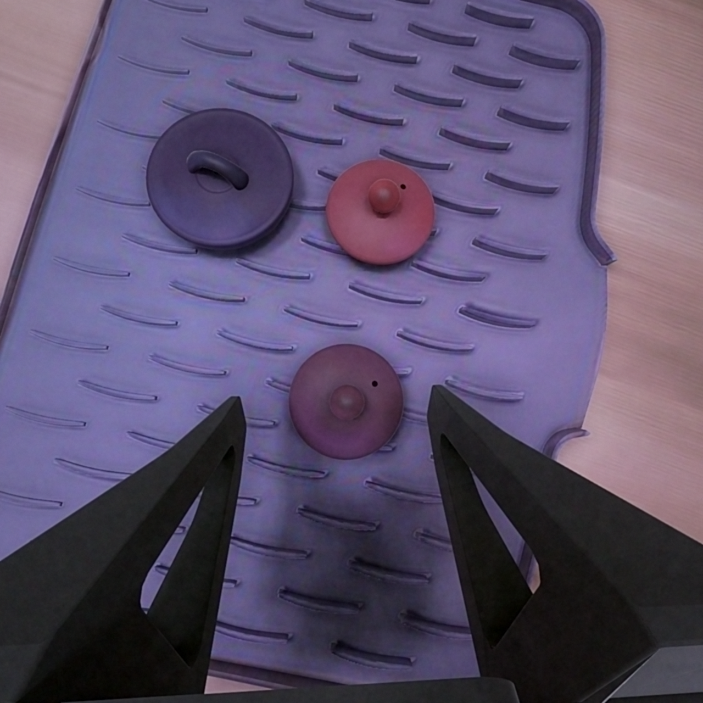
the purplish maroon teapot lid @ (361, 394) / the red teapot lid @ (363, 207) distance (metres) = 0.075
line length pixel (411, 101) to the dark purple teapot lid @ (196, 183) (metres) = 0.106
the red teapot lid @ (363, 207) camera distance (metres) = 0.149
pixel (286, 180) camera range (metres) = 0.150
the purplish maroon teapot lid @ (361, 394) distance to camera (metres) = 0.133
the dark purple teapot lid @ (196, 183) depth value (metres) = 0.147
Euclidean pixel (489, 244)–pixel (286, 180) (metres) = 0.090
